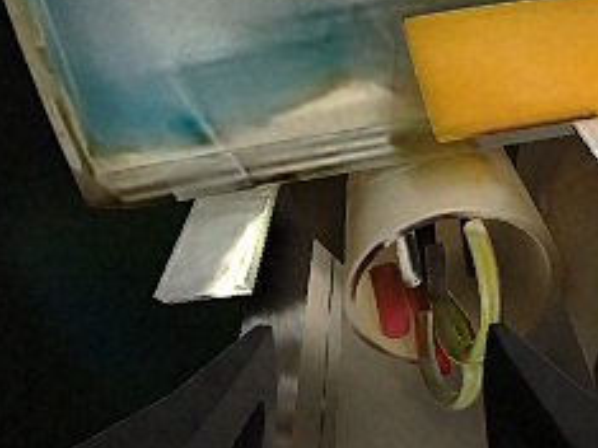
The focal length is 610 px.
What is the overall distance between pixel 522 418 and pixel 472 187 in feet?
0.486

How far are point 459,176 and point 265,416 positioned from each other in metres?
0.148

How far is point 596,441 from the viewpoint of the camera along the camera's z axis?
0.196 feet

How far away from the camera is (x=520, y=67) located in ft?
0.592

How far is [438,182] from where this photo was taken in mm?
225

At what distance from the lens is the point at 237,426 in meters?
0.087

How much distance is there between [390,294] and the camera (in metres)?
0.238

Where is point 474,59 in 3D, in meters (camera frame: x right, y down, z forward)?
(0.056, -0.053, 0.185)

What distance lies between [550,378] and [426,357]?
0.158 m

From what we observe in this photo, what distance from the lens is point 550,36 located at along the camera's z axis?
7.14 inches

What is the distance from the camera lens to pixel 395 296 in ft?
0.780

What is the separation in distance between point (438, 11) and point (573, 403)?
161mm

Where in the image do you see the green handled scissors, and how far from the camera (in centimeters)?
(464, 347), 20.1 centimeters

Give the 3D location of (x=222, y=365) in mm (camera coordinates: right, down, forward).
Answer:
(-12, 22, 91)

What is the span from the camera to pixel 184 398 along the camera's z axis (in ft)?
0.260
